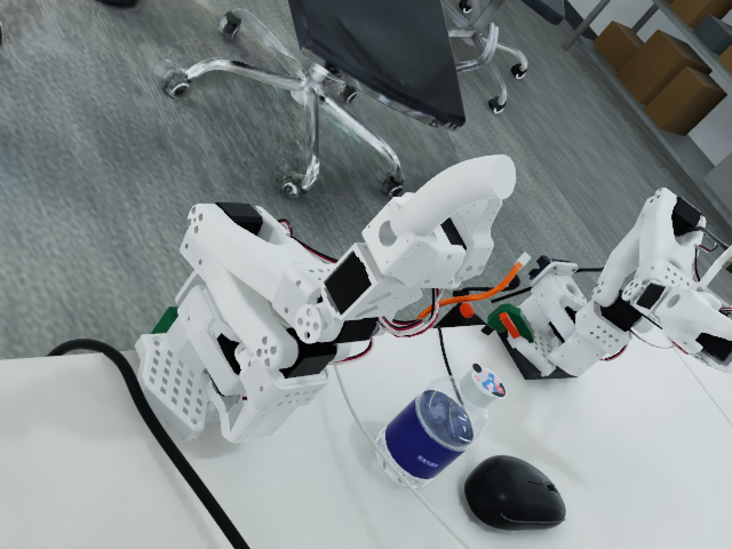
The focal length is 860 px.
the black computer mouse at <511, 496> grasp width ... 6.6 cm
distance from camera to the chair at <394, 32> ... 221.7 cm
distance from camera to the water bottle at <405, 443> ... 69.3 cm
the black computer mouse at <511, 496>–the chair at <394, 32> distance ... 168.8 cm
